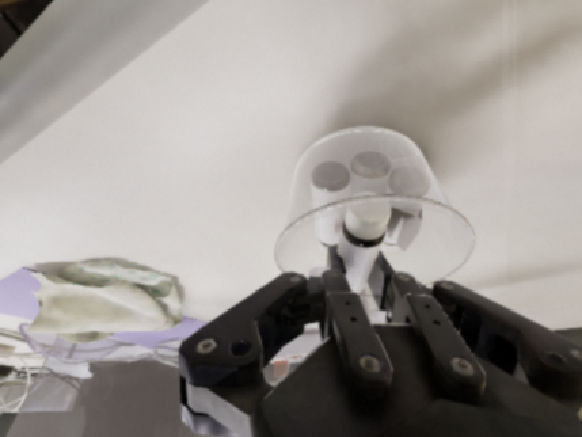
In terms of distance to the camera, between the cloth located at 78,310 and the small bottle located at 352,255 the larger belongs to the cloth.
In the real scene, the cloth located at 78,310 and the small bottle located at 352,255 are separated by 16.7 inches, point to point.
From where the picture was taken, point 423,320 is about 3.3 inches away.
Between point 19,162 and point 253,40, the one more in the foreground is point 253,40.
The distance between the lens and point 65,56 is 6.2 inches.
Looking at point 124,208 and point 525,168, the camera sits closer to point 525,168.
